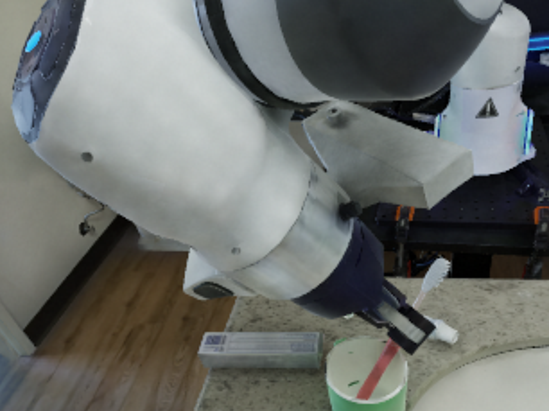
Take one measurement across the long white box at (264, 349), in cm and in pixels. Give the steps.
Physical size ≈ 14.8 cm
Edge pixels: (199, 349), (322, 349)
Size in the image = 322 − 199 = 123 px
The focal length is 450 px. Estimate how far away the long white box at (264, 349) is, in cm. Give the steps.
Distance from the camera = focal length × physical size ÷ size in the image = 450 × 14.8 ÷ 123 = 54.1 cm
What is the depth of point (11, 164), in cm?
178.3
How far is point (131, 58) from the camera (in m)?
0.170
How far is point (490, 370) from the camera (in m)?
0.554
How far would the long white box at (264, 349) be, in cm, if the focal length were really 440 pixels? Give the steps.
Distance from the camera = focal length × physical size ÷ size in the image = 440 × 14.8 ÷ 123 = 52.9 cm
